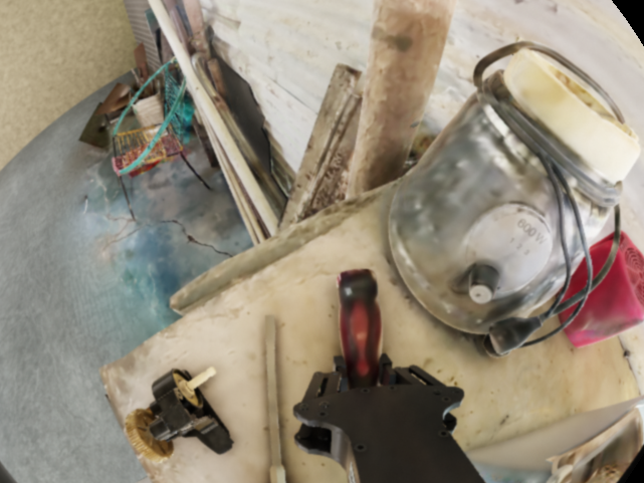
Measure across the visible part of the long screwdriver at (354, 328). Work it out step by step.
Actual size ≈ 3.1 cm
Edges: (339, 330), (382, 327)
Size in the image = √((382 − 339)² + (330 − 327)²) = 43 px
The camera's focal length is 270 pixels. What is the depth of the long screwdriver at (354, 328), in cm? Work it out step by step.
Depth = focal length × actual size ÷ size in the image = 270 × 3.1 ÷ 43 = 19.5 cm
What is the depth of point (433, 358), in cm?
20.0
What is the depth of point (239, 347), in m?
0.205
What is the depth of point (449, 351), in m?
0.202
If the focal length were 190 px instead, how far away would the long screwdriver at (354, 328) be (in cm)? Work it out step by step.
Depth = focal length × actual size ÷ size in the image = 190 × 3.1 ÷ 43 = 13.7 cm
